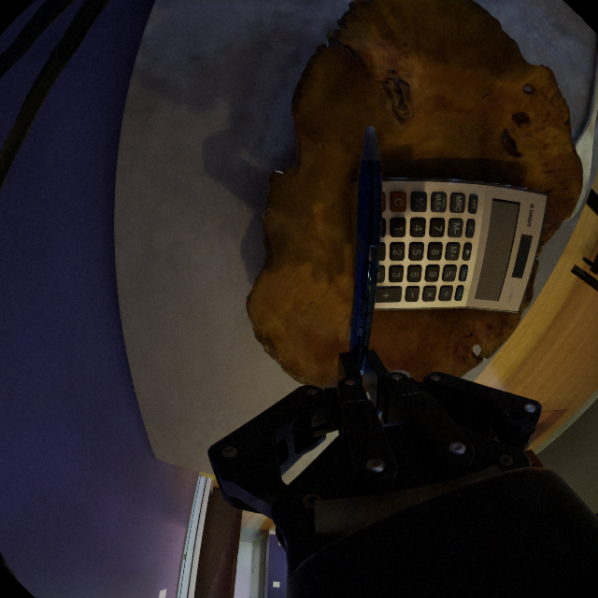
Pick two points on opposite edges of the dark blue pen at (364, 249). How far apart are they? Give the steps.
True span ≈ 1.1 cm
Opposite edges: (355, 249), (380, 251)
Apparent span = √((380 - 355)² + (251 - 249)²) = 25 px
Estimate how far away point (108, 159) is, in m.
0.175
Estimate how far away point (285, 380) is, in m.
0.300
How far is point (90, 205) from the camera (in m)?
0.172
